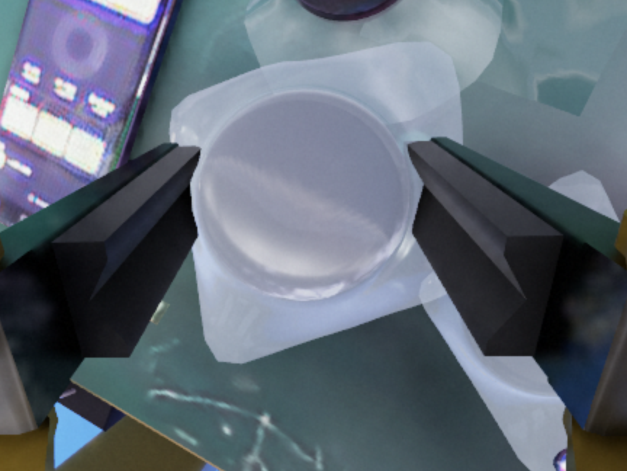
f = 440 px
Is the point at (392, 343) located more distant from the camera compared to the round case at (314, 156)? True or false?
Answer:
true
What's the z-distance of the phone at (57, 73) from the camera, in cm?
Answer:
around 20 centimetres
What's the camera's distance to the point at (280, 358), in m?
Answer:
around 0.20 metres
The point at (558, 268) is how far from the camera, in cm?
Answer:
around 6 centimetres
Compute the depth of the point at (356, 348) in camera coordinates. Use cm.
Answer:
around 19 centimetres
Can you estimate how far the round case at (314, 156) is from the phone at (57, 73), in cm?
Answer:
around 16 centimetres
